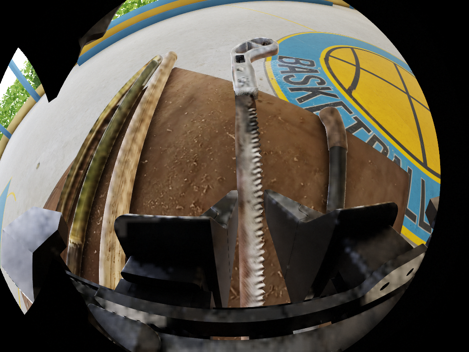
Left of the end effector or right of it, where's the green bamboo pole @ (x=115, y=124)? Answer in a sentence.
I'd say left.
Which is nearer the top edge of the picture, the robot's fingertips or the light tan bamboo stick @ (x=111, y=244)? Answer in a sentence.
The robot's fingertips are closer to the top edge than the light tan bamboo stick @ (x=111, y=244).
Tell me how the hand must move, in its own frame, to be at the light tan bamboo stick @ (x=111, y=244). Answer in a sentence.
Move 6 inches to the left, 3 inches down and 1 inch forward.
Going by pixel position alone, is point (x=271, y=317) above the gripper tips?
No.
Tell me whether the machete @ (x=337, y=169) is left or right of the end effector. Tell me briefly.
Right, no doubt.
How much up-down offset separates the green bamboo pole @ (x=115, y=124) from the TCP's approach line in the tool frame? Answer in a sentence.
It's 2 inches up.
